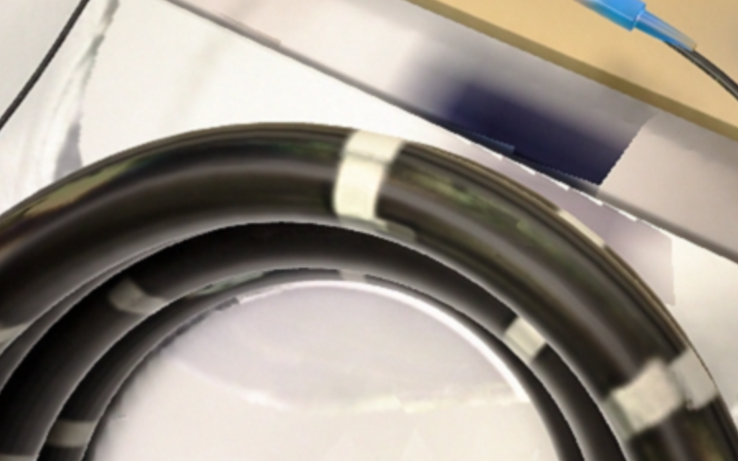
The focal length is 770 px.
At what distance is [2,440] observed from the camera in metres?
0.322

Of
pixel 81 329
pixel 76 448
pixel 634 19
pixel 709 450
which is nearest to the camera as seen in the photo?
pixel 709 450

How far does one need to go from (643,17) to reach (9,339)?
0.238 metres

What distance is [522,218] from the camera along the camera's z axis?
21.8cm

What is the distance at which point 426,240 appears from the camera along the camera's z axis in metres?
0.227

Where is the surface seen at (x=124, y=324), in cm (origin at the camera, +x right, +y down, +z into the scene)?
(-10.4, 4.0, 34.4)

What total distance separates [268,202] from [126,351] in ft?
0.592

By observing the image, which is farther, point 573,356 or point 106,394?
point 106,394

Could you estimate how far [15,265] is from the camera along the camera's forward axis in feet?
0.796

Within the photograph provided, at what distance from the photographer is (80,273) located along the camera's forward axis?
25.9 centimetres

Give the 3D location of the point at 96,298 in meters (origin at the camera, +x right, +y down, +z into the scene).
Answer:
(-0.109, 0.027, 0.323)

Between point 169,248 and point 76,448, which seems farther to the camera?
point 76,448

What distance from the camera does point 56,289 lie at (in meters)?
0.261

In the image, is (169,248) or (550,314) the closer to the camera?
(550,314)

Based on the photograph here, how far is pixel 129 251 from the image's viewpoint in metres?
0.261

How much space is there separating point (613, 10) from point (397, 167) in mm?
99

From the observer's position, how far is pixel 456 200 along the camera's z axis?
0.222 meters

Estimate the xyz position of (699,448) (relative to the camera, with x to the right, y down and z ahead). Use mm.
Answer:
(86, 57, 194)

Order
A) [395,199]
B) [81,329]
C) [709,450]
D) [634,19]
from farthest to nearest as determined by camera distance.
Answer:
[81,329]
[634,19]
[395,199]
[709,450]

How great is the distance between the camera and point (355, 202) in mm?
229

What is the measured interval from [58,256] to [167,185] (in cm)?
4.1

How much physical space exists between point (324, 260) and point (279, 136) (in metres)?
0.099

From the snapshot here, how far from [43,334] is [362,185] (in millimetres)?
167
